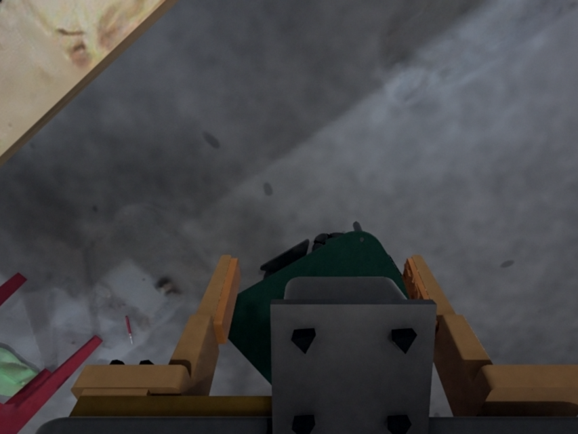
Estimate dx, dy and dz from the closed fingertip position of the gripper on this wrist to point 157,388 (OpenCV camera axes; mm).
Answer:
(-47, 20, -61)

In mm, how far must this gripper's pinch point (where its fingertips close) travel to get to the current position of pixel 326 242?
829

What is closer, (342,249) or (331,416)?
(331,416)

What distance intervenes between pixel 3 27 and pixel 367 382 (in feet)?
1.14

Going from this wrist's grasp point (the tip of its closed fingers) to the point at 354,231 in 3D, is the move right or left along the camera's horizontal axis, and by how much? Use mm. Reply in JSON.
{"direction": "right", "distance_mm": 149}

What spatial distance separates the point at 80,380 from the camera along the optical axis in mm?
85

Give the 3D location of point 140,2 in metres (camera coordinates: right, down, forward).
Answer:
(-0.108, -0.157, 0.244)

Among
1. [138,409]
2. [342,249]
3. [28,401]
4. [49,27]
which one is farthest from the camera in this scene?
[28,401]

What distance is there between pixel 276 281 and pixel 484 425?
794 mm

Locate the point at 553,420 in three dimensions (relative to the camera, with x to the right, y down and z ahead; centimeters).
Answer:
(5.8, 4.4, 6.9)

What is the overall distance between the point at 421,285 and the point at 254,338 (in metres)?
0.87

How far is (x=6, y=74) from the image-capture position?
26.7cm

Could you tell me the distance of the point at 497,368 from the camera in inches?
3.26

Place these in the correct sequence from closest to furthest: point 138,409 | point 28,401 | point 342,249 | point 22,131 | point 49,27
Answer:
point 138,409 → point 49,27 → point 22,131 → point 342,249 → point 28,401

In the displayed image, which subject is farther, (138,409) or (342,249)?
(342,249)

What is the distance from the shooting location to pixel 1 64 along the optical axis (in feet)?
0.87

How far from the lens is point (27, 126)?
0.28 metres

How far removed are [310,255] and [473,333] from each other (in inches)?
28.34

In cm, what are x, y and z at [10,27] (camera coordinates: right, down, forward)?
(-20.7, -14.2, 25.4)

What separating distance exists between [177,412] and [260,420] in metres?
0.02

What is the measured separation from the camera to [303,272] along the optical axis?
83.7 cm

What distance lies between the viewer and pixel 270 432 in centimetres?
6.9

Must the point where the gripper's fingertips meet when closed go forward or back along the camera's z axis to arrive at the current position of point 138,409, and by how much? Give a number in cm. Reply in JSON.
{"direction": "back", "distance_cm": 6.5}

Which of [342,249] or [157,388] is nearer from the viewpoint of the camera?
[157,388]

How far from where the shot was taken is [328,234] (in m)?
1.02

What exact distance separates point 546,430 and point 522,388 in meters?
0.01

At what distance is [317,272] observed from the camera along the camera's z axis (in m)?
0.84
